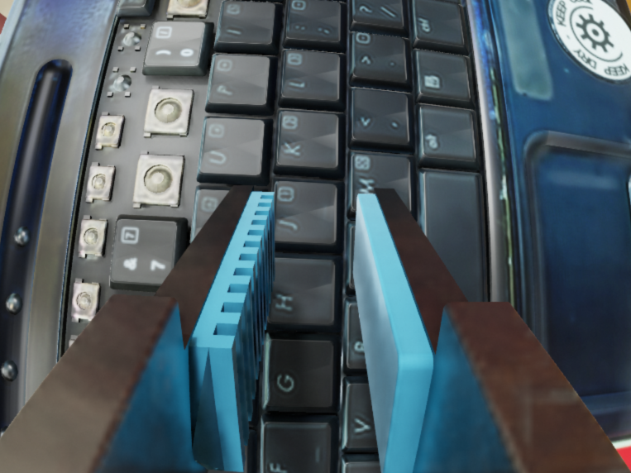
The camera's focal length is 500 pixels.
> What's the distance to the spot at pixel 180,188 from the camera position? A rough figure will do.
12 cm
> What's the distance to the spot at pixel 540,355 from the camera position? A rough figure will do.
3 cm
> What's the distance to the keycap at 176,52 from the camera position? A rough figure will do.
12 cm
> What's the distance to the spot at pixel 70,470 from the camera position? A rough figure will do.
2 cm
> What's the distance to the spot at pixel 574,284 from the camera position? A rough figure will do.
12 cm
> What's the distance to the spot at pixel 135,29 from the camera position? A rough figure will do.
13 cm
> quick q: the spot at pixel 18,165 farther from cam than the spot at pixel 418,241? Yes or no?
Yes
